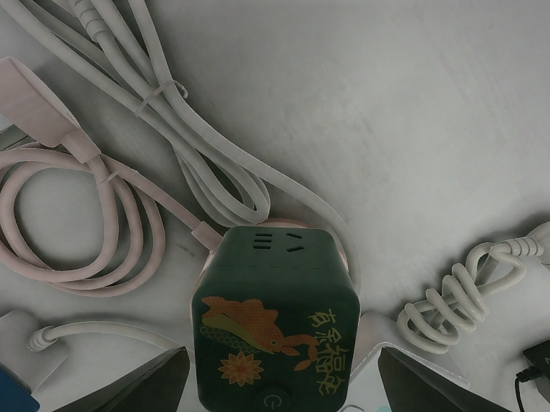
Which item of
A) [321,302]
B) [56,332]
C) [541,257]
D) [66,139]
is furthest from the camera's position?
[56,332]

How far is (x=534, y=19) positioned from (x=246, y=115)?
159 millimetres

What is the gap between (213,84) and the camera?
147mm

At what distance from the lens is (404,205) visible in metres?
0.165

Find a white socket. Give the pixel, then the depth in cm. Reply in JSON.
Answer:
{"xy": [26, 332], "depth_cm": 18.9}

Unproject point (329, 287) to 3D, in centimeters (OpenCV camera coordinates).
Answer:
(1.8, 2.7, 8.7)

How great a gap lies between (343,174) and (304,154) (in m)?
0.027

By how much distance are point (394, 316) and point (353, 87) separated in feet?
0.528

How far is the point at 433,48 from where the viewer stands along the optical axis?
13.8cm

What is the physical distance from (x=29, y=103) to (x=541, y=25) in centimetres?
24.8

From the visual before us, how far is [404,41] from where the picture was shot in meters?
0.137

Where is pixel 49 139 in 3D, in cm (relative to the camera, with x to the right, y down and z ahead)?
(-10.3, -3.0, 12.9)

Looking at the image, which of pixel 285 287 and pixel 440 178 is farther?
pixel 440 178

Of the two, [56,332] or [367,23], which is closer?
[367,23]

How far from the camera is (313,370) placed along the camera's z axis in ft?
0.306

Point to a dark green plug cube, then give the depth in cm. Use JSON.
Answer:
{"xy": [276, 343], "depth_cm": 9.0}

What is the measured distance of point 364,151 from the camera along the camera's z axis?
156mm

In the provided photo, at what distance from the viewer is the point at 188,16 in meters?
0.138

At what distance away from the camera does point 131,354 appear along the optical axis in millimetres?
209
